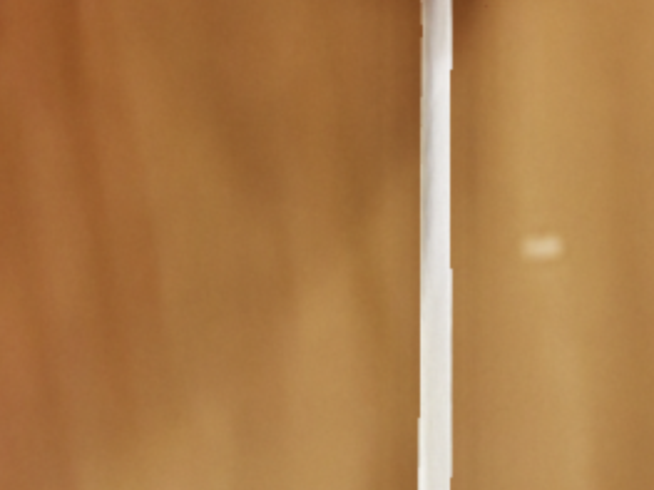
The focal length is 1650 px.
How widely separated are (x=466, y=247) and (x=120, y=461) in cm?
3.7

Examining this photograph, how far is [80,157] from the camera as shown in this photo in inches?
5.75

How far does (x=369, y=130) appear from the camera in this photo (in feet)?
0.46

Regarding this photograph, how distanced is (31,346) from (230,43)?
1.31 inches

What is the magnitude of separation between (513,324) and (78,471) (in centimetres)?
4.2

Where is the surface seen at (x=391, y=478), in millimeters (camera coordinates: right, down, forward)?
(6, 20, 145)

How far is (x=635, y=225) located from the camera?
13.7 cm

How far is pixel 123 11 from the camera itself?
14.3cm

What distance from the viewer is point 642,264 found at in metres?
0.14

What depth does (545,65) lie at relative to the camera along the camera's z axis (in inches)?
5.37

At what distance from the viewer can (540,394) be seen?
14.1 centimetres

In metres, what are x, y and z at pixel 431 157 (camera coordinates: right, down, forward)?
(0.008, -0.007, 0.127)

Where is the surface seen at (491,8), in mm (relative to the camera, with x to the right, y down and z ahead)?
(14, -20, 136)

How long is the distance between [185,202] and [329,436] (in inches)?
0.95

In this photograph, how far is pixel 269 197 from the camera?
143mm

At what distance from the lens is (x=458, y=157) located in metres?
0.14
